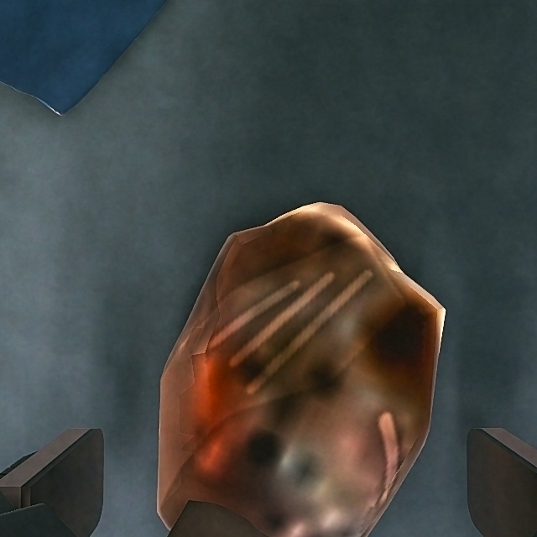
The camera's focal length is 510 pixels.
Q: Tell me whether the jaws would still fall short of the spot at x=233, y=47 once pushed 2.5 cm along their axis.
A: No
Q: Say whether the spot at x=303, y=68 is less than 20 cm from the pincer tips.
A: Yes
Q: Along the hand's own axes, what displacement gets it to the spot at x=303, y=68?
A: 0.6 cm to the right, 10.3 cm up and 1.2 cm forward
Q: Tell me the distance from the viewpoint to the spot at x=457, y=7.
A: 13.9 cm
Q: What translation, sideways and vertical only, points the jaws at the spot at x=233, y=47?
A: 1.4 cm to the left and 10.9 cm up
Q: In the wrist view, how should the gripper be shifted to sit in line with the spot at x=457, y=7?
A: 4.7 cm to the right and 11.8 cm up
